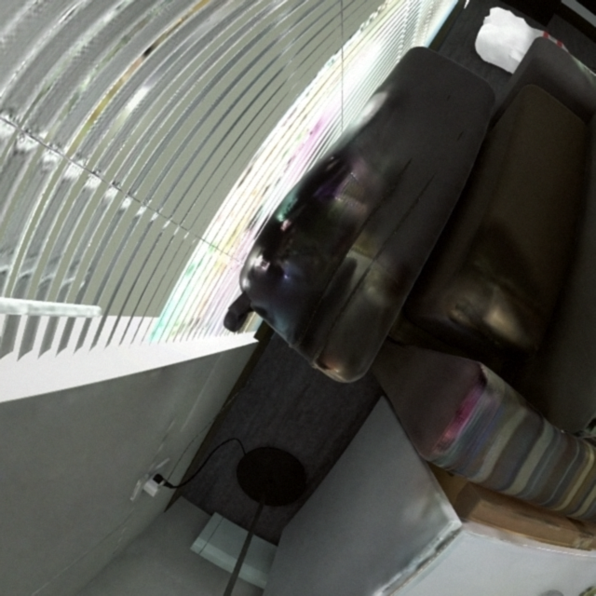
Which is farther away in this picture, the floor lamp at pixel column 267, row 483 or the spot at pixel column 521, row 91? The floor lamp at pixel column 267, row 483, it's more distant.
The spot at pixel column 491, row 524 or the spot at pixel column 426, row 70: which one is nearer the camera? the spot at pixel column 491, row 524
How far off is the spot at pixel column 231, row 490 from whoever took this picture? The spot at pixel column 231, row 490 sits about 92.9 cm away.
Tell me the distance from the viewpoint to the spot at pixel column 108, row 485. The camera is 32.1 cm from the spot at pixel column 108, row 485.
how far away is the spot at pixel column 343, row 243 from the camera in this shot Its depth is about 47.0 cm.
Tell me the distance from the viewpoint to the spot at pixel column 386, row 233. That's 46.7 cm.
